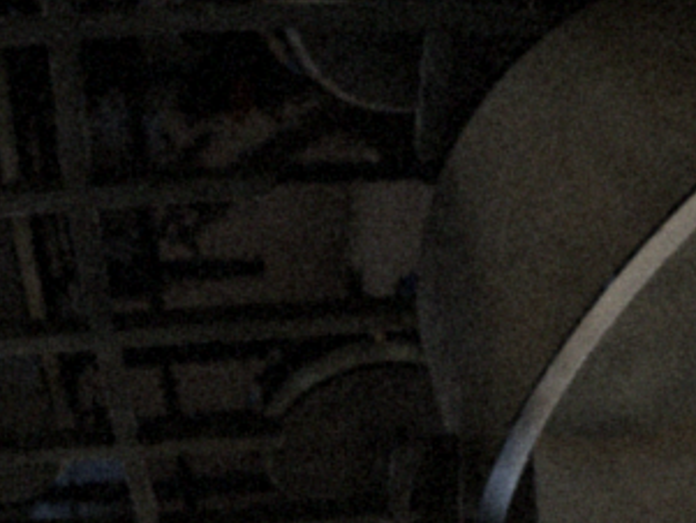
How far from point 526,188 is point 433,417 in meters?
0.213

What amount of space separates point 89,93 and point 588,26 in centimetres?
18.6

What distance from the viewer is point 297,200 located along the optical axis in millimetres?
298

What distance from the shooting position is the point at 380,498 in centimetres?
30.9

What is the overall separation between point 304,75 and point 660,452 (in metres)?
0.186

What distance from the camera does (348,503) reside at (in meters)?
0.307

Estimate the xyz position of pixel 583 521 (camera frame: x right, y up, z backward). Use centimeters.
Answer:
(7.1, -7.9, -21.1)

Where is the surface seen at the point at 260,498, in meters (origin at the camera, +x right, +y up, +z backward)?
(-0.048, -0.122, -0.378)

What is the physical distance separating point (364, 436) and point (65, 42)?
21.0cm

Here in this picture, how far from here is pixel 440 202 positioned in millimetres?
169

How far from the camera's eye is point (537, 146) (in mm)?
133

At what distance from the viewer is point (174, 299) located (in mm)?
312

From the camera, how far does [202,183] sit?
217 millimetres

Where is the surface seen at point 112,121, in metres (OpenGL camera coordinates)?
(-0.089, 0.053, -0.270)

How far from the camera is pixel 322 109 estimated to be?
280mm

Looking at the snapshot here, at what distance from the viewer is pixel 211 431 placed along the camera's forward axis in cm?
27.1
